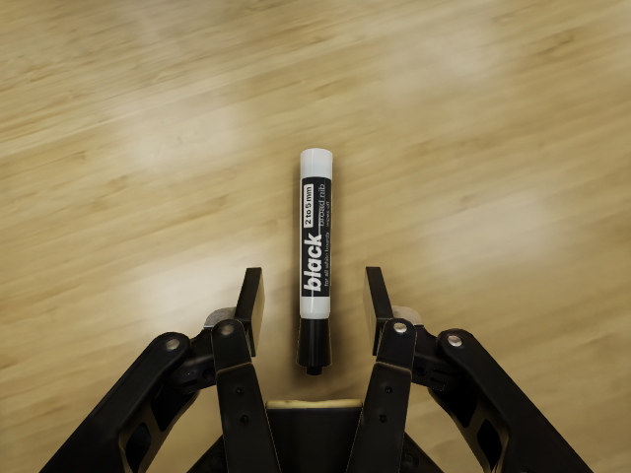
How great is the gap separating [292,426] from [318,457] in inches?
0.45

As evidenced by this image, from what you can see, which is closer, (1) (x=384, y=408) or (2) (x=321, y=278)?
(1) (x=384, y=408)

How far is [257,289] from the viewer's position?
0.494 feet

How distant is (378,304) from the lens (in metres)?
0.141

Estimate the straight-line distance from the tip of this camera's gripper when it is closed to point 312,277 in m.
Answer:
0.006

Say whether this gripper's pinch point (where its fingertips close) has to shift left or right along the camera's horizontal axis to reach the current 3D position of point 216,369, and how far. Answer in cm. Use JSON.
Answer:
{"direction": "left", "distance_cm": 3.1}

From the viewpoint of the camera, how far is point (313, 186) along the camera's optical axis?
18.6 cm

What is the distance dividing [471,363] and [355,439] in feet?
0.160

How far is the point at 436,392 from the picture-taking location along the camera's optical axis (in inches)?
5.05

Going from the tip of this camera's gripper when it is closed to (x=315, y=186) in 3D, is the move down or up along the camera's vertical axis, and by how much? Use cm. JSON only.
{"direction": "up", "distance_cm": 4.8}

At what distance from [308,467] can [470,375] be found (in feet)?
0.188

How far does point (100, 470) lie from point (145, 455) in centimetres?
2.4

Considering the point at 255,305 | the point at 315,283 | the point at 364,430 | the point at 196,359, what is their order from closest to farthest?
the point at 364,430
the point at 196,359
the point at 255,305
the point at 315,283

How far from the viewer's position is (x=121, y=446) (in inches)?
3.68

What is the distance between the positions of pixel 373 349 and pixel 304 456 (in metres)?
0.060

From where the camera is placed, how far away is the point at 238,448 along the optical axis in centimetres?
8.6

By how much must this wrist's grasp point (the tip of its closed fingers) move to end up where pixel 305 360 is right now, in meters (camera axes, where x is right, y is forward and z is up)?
(-0.004, 0.000, -0.041)

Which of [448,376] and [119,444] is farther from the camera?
[448,376]

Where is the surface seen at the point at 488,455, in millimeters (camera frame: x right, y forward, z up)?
(54, 106, -68)

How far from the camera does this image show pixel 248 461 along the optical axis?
0.083 metres

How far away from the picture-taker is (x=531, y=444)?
0.090 m

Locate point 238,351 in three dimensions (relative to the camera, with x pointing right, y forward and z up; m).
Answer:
(-0.026, 0.117, -0.039)

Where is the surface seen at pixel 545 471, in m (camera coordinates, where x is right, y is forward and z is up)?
(0.057, 0.085, -0.058)

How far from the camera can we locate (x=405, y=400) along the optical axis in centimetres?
9.7

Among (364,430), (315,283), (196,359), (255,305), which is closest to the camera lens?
(364,430)

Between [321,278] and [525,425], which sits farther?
[321,278]
